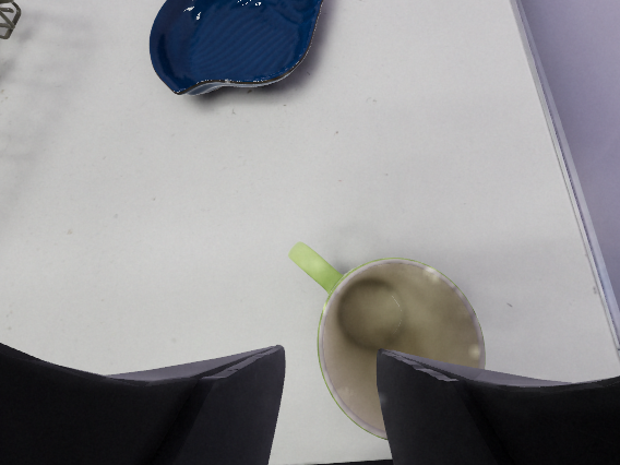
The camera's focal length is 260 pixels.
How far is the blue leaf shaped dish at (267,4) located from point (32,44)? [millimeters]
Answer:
Somewhere around 276 mm.
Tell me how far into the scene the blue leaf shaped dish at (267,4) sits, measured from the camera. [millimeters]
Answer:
Maybe 278 mm.
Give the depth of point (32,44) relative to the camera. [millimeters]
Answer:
306 mm from the camera.
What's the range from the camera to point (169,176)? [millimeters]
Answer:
Close to 268 mm.
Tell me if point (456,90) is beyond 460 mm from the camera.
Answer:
no
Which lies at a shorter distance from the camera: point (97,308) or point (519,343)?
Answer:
Pretty sure it's point (519,343).
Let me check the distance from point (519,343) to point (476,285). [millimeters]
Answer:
Best guess: 55 mm.
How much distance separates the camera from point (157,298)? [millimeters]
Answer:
Point (157,298) sits about 252 mm away.
